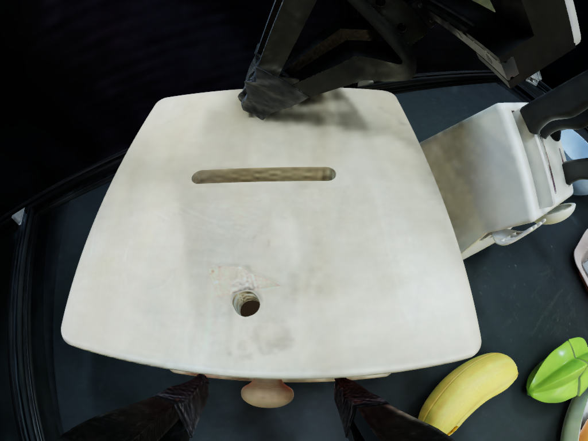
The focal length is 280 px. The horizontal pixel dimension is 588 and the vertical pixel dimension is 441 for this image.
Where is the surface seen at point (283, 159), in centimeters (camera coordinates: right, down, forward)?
(-0.4, -2.6, 11.5)

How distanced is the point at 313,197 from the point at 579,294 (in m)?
0.316

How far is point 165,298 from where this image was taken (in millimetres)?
81

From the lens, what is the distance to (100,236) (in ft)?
0.308

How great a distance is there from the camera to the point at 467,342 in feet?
0.229

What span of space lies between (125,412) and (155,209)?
0.079 metres

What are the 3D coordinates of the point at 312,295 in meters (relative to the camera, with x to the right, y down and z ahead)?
(0.006, 0.023, 0.082)

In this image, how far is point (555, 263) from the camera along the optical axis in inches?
7.70

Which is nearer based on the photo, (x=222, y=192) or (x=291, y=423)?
(x=222, y=192)

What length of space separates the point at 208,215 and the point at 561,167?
20.3cm

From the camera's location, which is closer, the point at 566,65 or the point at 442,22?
the point at 442,22

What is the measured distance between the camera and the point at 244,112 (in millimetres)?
136

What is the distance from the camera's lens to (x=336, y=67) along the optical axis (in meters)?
0.091

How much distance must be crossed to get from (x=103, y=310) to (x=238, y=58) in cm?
26.7

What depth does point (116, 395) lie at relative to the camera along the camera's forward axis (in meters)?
0.145

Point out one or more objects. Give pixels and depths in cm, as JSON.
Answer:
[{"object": "utensil", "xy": [509, 239], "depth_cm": 12.8}, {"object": "wooden toy coin box", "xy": [347, 191], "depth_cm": 10.4}, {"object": "cleaver", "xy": [554, 101], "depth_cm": 7.5}, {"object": "green toy vegetable", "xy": [558, 384], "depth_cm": 10.7}, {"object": "toy paring knife", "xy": [576, 170], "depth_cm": 10.2}, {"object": "yellow toy banana", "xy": [467, 396], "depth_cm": 11.8}]

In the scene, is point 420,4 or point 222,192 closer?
point 420,4

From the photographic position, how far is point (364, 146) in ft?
0.391
